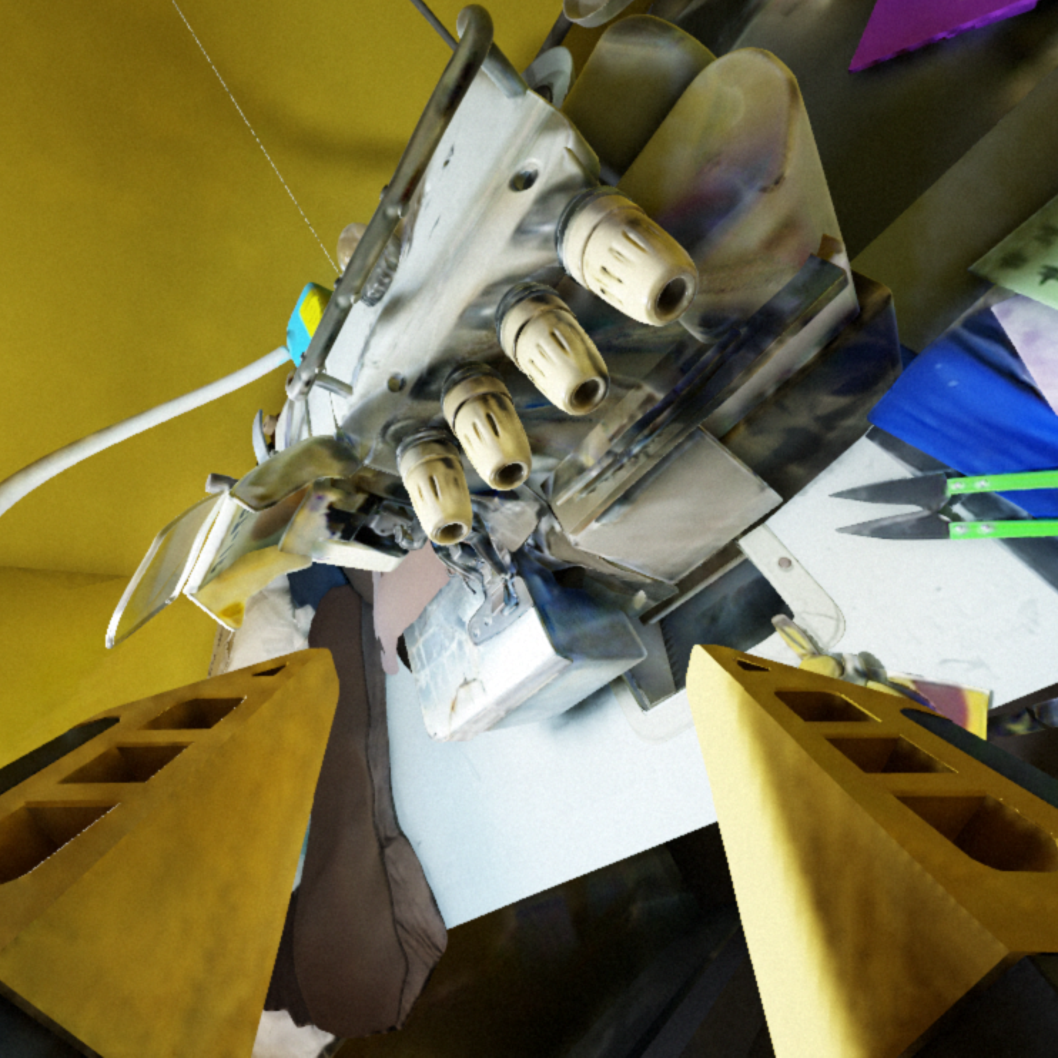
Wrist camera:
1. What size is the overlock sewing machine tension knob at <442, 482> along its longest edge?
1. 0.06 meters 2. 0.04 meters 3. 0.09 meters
2
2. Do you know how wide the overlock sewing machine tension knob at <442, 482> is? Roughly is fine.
0.02 meters
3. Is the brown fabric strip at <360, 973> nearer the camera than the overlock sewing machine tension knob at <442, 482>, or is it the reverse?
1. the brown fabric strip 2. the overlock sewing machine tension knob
2
